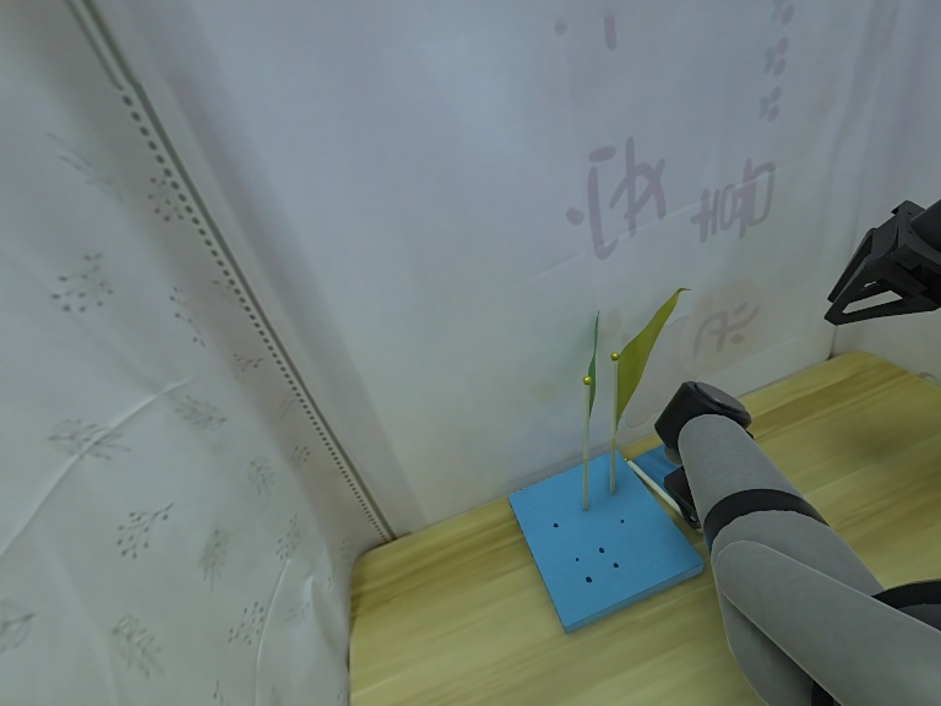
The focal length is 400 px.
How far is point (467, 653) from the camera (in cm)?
50.7
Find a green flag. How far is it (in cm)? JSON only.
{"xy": [587, 387], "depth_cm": 42.3}
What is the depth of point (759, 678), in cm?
16.9
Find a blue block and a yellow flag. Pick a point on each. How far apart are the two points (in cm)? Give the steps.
Blue block: pixel (621, 532), depth ≈ 55.2 cm
Yellow flag: pixel (629, 364), depth ≈ 48.0 cm
Gap in the image plane ≈ 23.7 cm
Depth gap = 55.2 − 48.0 = 7.2 cm
Total distance = √(gap in the image plane² + depth gap²) = √(23.7² + 7.2²) = 24.8 cm
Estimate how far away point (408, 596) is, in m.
0.58
